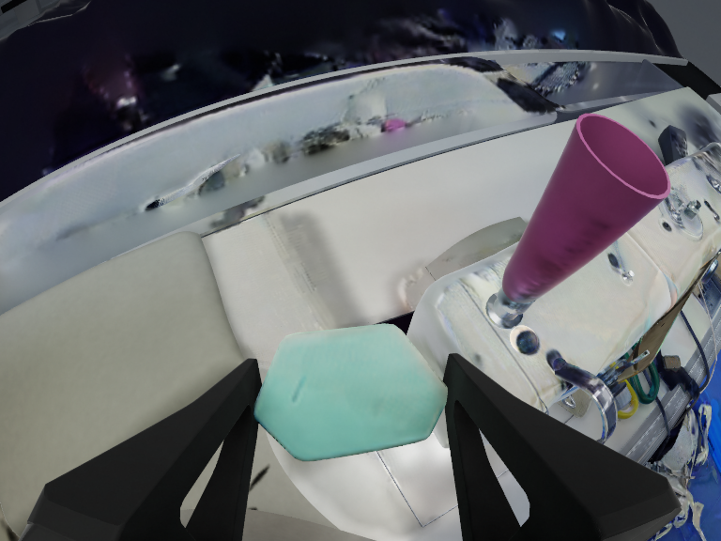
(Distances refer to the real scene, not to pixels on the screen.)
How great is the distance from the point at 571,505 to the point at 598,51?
1.627 meters

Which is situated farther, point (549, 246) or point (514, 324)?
point (514, 324)

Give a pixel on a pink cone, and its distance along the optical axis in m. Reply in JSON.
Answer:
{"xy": [579, 195], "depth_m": 0.095}

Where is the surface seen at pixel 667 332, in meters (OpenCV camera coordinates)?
(0.216, 0.043, 0.199)

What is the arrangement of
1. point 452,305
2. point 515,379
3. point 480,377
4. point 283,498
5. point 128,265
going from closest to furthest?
point 480,377
point 515,379
point 452,305
point 283,498
point 128,265

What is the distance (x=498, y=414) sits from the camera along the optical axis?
71 millimetres

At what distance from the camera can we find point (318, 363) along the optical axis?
0.105m

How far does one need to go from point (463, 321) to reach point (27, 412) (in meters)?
0.475

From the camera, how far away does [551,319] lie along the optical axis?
17.7 cm

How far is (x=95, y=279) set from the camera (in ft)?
1.287

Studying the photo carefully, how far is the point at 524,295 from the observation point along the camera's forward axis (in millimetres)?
146

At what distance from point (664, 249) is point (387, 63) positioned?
751mm

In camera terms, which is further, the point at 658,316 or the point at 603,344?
the point at 658,316

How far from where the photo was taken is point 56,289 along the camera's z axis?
1.244ft

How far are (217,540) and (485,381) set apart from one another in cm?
8.2

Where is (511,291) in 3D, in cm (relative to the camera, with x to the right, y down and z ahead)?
(6.5, 0.9, 15.1)

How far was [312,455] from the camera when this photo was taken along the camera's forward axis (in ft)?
0.342

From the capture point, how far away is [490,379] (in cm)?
8.7
